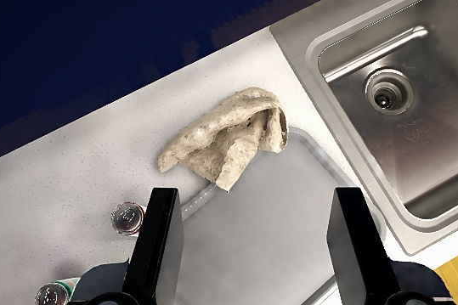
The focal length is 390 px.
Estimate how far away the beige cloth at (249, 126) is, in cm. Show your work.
Real span: about 21.2 cm
Endpoints: (193, 170), (280, 102)
Span in the image = sqrt((280 - 193)^2 + (170 - 102)^2) = 110 px
Distance from the camera = focal length * real span / span in the image = 390 * 21.2 / 110 = 75.2 cm
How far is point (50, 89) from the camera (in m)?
0.129
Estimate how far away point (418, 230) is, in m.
0.756
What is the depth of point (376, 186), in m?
0.772
